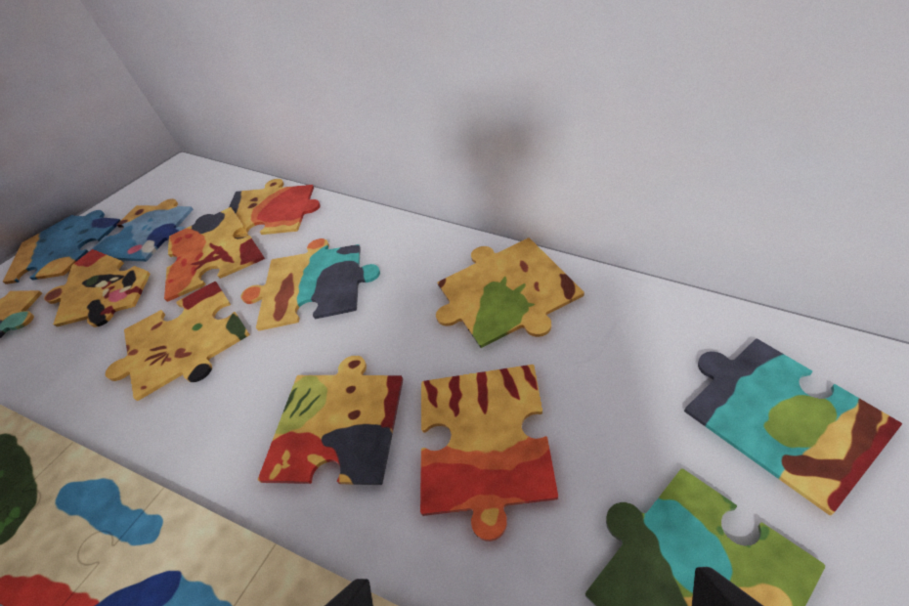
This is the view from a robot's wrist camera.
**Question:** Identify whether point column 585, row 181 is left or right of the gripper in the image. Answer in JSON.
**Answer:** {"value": "right"}

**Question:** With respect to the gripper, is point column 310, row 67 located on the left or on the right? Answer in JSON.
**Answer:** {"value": "left"}

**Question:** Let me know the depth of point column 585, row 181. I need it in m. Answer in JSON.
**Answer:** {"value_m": 0.228}

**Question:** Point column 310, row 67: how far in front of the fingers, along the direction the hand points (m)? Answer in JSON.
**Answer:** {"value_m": 0.210}

